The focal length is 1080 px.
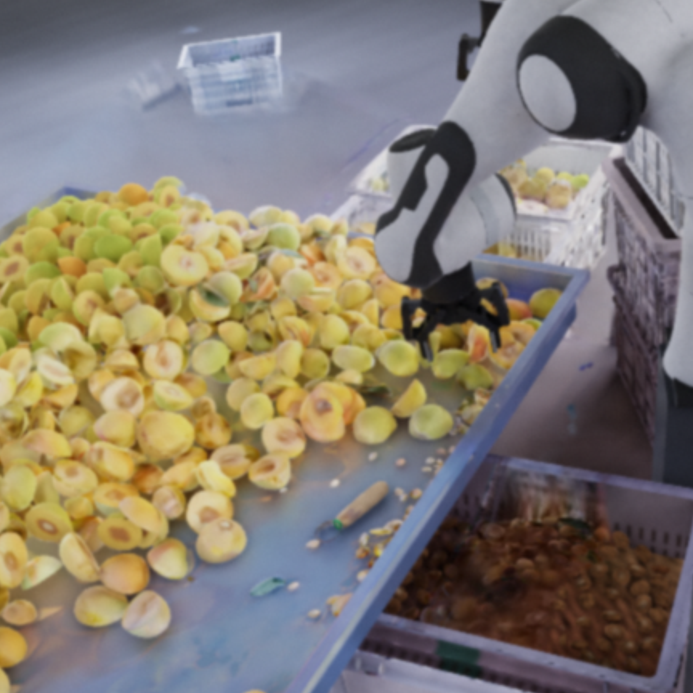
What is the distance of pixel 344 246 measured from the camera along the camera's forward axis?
5.984ft

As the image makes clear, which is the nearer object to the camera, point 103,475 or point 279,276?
point 103,475

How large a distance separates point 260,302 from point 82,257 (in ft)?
1.006

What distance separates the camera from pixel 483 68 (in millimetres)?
1040

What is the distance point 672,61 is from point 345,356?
30.91 inches

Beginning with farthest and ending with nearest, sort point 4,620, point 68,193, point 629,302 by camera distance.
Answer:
point 68,193, point 629,302, point 4,620

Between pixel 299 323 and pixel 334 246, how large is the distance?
234 mm

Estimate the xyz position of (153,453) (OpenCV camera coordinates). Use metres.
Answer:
(-0.261, 0.144, 1.460)

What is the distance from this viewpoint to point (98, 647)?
4.086ft

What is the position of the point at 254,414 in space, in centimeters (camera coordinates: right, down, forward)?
(-12.6, 9.3, 147.5)

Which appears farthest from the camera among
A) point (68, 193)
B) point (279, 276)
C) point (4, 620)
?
point (68, 193)

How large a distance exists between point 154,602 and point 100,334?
0.448 metres

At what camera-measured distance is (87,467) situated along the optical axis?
1.414 m

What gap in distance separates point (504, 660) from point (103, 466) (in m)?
0.574

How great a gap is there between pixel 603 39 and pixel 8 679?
93.1 centimetres

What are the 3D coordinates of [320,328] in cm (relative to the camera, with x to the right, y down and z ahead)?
(-3.9, -2.7, 161.5)

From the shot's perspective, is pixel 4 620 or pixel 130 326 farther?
pixel 130 326

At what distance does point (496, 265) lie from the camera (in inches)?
68.61

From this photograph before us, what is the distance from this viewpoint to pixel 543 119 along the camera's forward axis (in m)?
0.910

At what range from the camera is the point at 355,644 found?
1225mm

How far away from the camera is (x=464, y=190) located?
112.8 cm

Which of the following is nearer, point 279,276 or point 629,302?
point 279,276

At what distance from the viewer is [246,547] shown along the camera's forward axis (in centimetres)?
134.7
